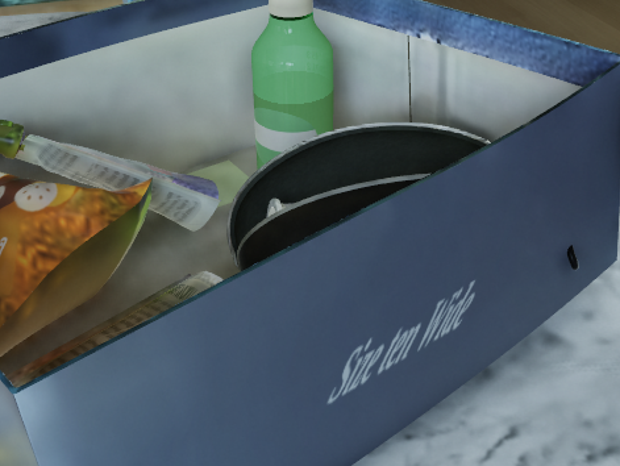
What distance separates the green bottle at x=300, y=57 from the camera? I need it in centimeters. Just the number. 53.4
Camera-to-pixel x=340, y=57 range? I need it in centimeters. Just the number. 60.6
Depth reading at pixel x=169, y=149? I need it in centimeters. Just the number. 61.4
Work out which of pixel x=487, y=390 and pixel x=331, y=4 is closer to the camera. pixel x=487, y=390
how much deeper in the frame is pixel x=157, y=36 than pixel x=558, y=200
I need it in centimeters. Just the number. 15.5
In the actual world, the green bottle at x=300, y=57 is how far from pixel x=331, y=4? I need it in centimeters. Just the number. 7.7
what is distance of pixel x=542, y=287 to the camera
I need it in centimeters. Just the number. 45.2
